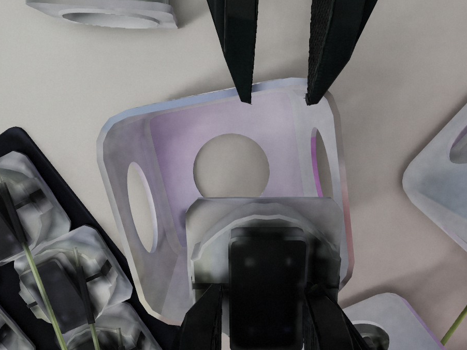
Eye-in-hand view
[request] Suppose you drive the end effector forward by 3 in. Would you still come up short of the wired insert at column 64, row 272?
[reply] No.
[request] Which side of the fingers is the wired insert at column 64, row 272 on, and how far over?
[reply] Left by 9.4 cm.
